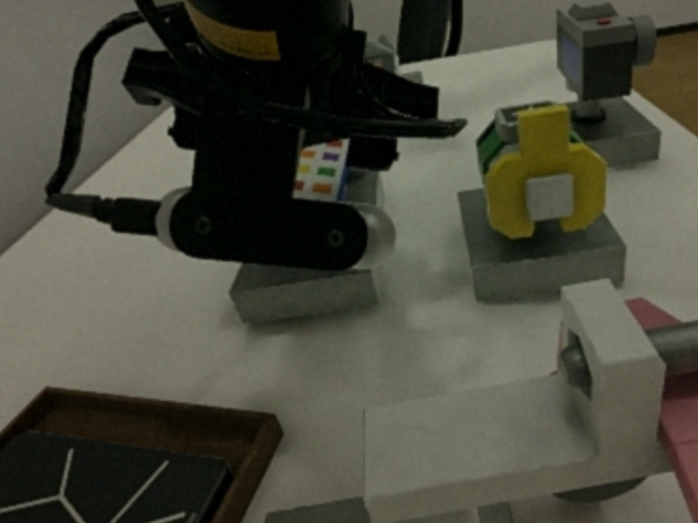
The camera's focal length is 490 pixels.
Camera distance of the yellow plate at (584,166) (inches)? Return JSON. -> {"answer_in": 9}
I'd like the distance from the camera to the surface at (47,420). I need it in inches. Return JSON. -> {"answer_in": 11}
please estimate depth for the surface at (495,484)
I need it in inches. Return JSON. -> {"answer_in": 4}
Any idea how far the surface at (495,484) is from the yellow plate at (584,166) (inches)? Return JSON. -> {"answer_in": 7}
What depth does the camera see the surface at (81,6) at (inches)? Return JSON. -> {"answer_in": 25}
How far off is the surface at (375,78) from whoever took this picture (inches)? Return JSON. -> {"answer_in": 9}
How far does the surface at (283,93) lie from the point of view of this shot (inches)? Return JSON. -> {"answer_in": 7}
